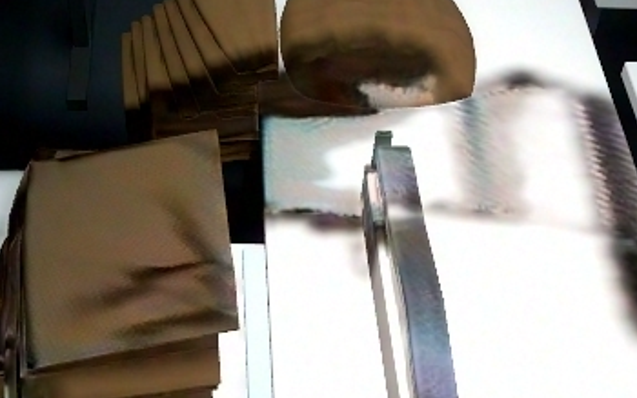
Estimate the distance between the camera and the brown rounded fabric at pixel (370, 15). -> approx. 2.03 m
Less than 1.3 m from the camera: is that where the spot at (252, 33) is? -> no
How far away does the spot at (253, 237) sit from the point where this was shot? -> approx. 2.20 m
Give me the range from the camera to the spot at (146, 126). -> approx. 2.01 m
